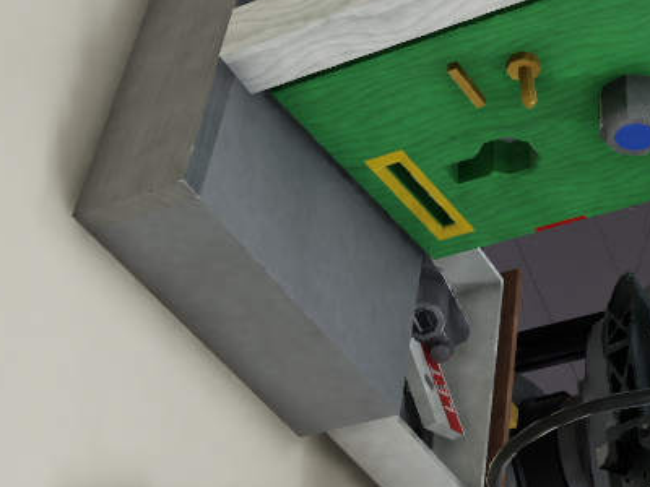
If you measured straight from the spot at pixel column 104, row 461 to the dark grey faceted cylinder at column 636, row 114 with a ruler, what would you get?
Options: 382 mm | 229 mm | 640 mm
229 mm
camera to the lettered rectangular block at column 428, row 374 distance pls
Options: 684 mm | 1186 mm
684 mm
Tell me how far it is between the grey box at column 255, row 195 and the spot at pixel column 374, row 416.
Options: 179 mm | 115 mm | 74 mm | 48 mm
115 mm
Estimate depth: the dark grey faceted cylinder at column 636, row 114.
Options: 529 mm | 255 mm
529 mm
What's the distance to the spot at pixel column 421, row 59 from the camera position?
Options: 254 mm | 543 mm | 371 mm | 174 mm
543 mm
